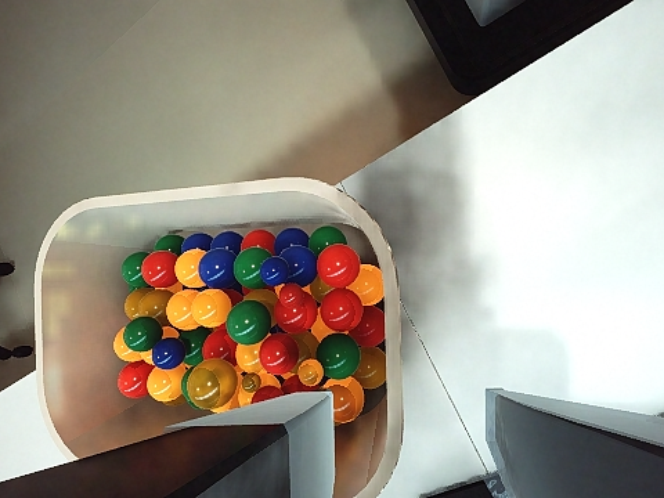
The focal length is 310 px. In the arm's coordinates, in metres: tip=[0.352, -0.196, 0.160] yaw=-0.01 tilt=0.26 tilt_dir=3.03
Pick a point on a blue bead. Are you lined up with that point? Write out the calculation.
Blue bead: pixel (162, 354)
Spot straight below the gripper: (436, 322)
Error right in the picture: about -0.111 m
Error up in the picture: about -0.011 m
Picture right, in the arm's axes = (cos(yaw), sin(yaw)) = (cos(-0.01), sin(-0.01)) = (1.000, -0.010)
Picture up, in the arm's axes = (-sin(yaw), cos(yaw)) = (0.010, 1.000)
Move = error right * picture right + error up * picture up = -0.111 * (1.000, -0.010) + (-0.011) * (0.010, 1.000) = (-0.111, -0.010) m
Goal = tip + move = (0.352, -0.196) + (-0.111, -0.010) = (0.241, -0.206) m
Distance to move = sqrt((-0.111)^2 + (-0.010)^2) = 0.111 m
Lined up (within 0.02 m)? 0.111 >= 0.02, so no
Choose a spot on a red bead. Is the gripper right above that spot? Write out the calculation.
Red bead: pixel (281, 361)
Spot straight below the gripper: (436, 322)
Error right in the picture: about -0.054 m
Error up in the picture: about -0.008 m
Picture right, in the arm's axes = (cos(yaw), sin(yaw)) = (cos(-0.01), sin(-0.01)) = (1.000, -0.010)
Picture up, in the arm's axes = (-sin(yaw), cos(yaw)) = (0.010, 1.000)
Move = error right * picture right + error up * picture up = -0.054 * (1.000, -0.010) + (-0.008) * (0.010, 1.000) = (-0.054, -0.007) m
Goal = tip + move = (0.352, -0.196) + (-0.054, -0.007) = (0.298, -0.203) m
Distance to move = sqrt((-0.054)^2 + (-0.007)^2) = 0.054 m
Lined up (within 0.02 m)? 0.054 >= 0.02, so no
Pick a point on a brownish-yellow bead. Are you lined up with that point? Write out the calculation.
Brownish-yellow bead: pixel (216, 374)
Spot straight below the gripper: (436, 322)
Error right in the picture: about -0.082 m
Error up in the picture: about -0.015 m
Picture right, in the arm's axes = (cos(yaw), sin(yaw)) = (cos(-0.01), sin(-0.01)) = (1.000, -0.010)
Picture up, in the arm's axes = (-sin(yaw), cos(yaw)) = (0.010, 1.000)
Move = error right * picture right + error up * picture up = -0.082 * (1.000, -0.010) + (-0.015) * (0.010, 1.000) = (-0.082, -0.014) m
Goal = tip + move = (0.352, -0.196) + (-0.082, -0.014) = (0.270, -0.210) m
Distance to move = sqrt((-0.082)^2 + (-0.014)^2) = 0.083 m
Lined up (within 0.02 m)? 0.083 >= 0.02, so no
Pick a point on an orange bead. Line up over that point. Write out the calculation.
Orange bead: pixel (205, 314)
Spot straight below the gripper: (436, 322)
Error right in the picture: about -0.087 m
Error up in the picture: about 0.008 m
Picture right, in the arm's axes = (cos(yaw), sin(yaw)) = (cos(-0.01), sin(-0.01)) = (1.000, -0.010)
Picture up, in the arm's axes = (-sin(yaw), cos(yaw)) = (0.010, 1.000)
Move = error right * picture right + error up * picture up = -0.087 * (1.000, -0.010) + 0.008 * (0.010, 1.000) = (-0.087, 0.009) m
Goal = tip + move = (0.352, -0.196) + (-0.087, 0.009) = (0.265, -0.187) m
Distance to move = sqrt((-0.087)^2 + 0.009^2) = 0.087 m
Lined up already (within 0.02 m)? 0.087 >= 0.02, so no
